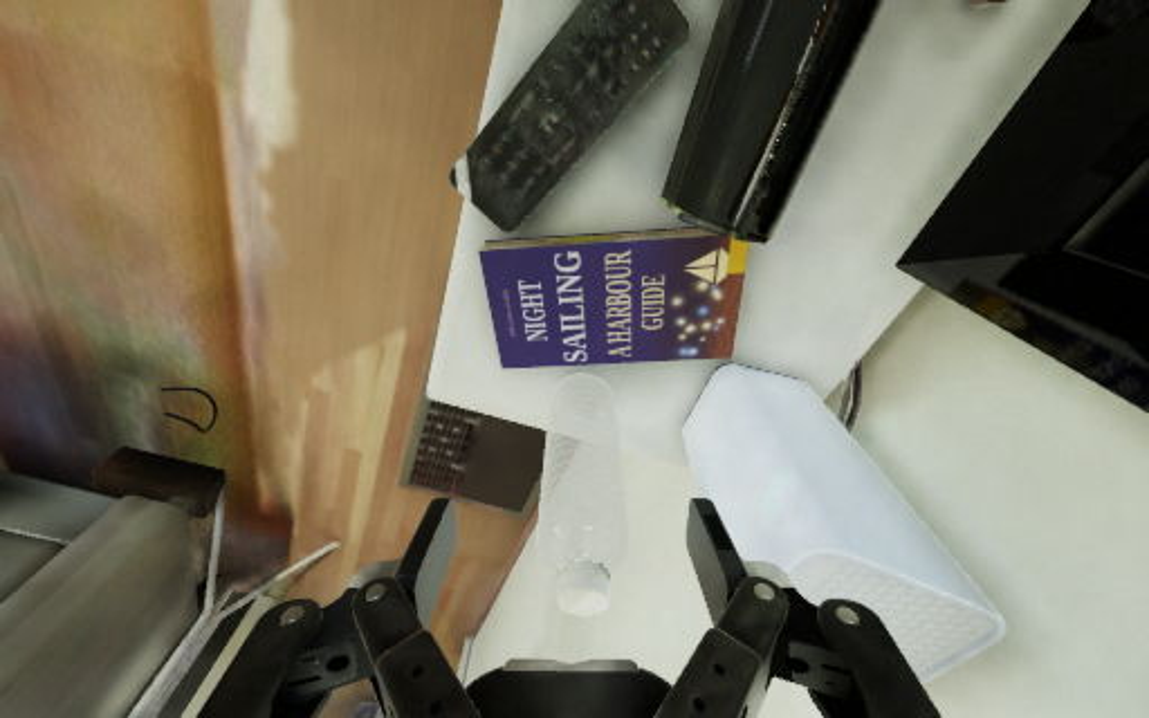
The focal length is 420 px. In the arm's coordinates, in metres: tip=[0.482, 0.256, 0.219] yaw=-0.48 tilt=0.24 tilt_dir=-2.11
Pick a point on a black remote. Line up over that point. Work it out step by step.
Black remote: pixel (607, 39)
Going straight down, the gripper lands at: (576, 303)
Offset right in the picture ≈ 0.018 m
Offset up in the picture ≈ 0.160 m
Picture right, in the arm's axes = (cos(yaw), sin(yaw)) = (cos(-0.48), sin(-0.48)) = (0.887, -0.462)
Picture up, in the arm's axes = (-sin(yaw), cos(yaw)) = (0.462, 0.887)
Move = offset right × picture right + offset up × picture up = 0.018 × (0.887, -0.462) + 0.160 × (0.462, 0.887) = (0.090, 0.134) m
Goal = tip + move = (0.482, 0.256) + (0.090, 0.134) = (0.572, 0.390) m
Distance to move = √(0.090² + 0.134²) = 0.161 m
Lined up to begin with (within 0.02 m)? 0.161 ≥ 0.02, so no
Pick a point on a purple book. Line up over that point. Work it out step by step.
Purple book: pixel (665, 313)
Going straight down, the gripper lands at: (576, 303)
Offset right in the picture ≈ 0.069 m
Offset up in the picture ≈ -0.008 m
Picture right, in the arm's axes = (cos(yaw), sin(yaw)) = (cos(-0.48), sin(-0.48)) = (0.887, -0.462)
Picture up, in the arm's axes = (-sin(yaw), cos(yaw)) = (0.462, 0.887)
Move = offset right × picture right + offset up × picture up = 0.069 × (0.887, -0.462) + (-0.008) × (0.462, 0.887) = (0.058, -0.039) m
Goal = tip + move = (0.482, 0.256) + (0.058, -0.039) = (0.540, 0.217) m
Distance to move = √(0.058² + (-0.039)²) = 0.070 m
Lined up to begin with (within 0.02 m)? 0.070 ≥ 0.02, so no
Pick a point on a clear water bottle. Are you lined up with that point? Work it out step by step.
Clear water bottle: pixel (591, 485)
Going straight down, the gripper lands at: (576, 303)
Offset right in the picture ≈ 0.010 m
Offset up in the picture ≈ -0.076 m
Picture right, in the arm's axes = (cos(yaw), sin(yaw)) = (cos(-0.48), sin(-0.48)) = (0.887, -0.462)
Picture up, in the arm's axes = (-sin(yaw), cos(yaw)) = (0.462, 0.887)
Move = offset right × picture right + offset up × picture up = 0.010 × (0.887, -0.462) + (-0.076) × (0.462, 0.887) = (-0.026, -0.072) m
Goal = tip + move = (0.482, 0.256) + (-0.026, -0.072) = (0.456, 0.184) m
Distance to move = √((-0.026)² + (-0.072)²) = 0.077 m
Lined up (within 0.02 m)? 0.077 ≥ 0.02, so no
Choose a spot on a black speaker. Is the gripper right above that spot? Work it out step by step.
Black speaker: pixel (786, 50)
Going straight down, the gripper lands at: (576, 303)
Offset right in the picture ≈ 0.099 m
Offset up in the picture ≈ 0.152 m
Picture right, in the arm's axes = (cos(yaw), sin(yaw)) = (cos(-0.48), sin(-0.48)) = (0.887, -0.462)
Picture up, in the arm's axes = (-sin(yaw), cos(yaw)) = (0.462, 0.887)
Move = offset right × picture right + offset up × picture up = 0.099 × (0.887, -0.462) + 0.152 × (0.462, 0.887) = (0.158, 0.089) m
Goal = tip + move = (0.482, 0.256) + (0.158, 0.089) = (0.640, 0.345) m
Distance to move = √(0.158² + 0.089²) = 0.181 m
Lined up (within 0.02 m)? 0.181 ≥ 0.02, so no
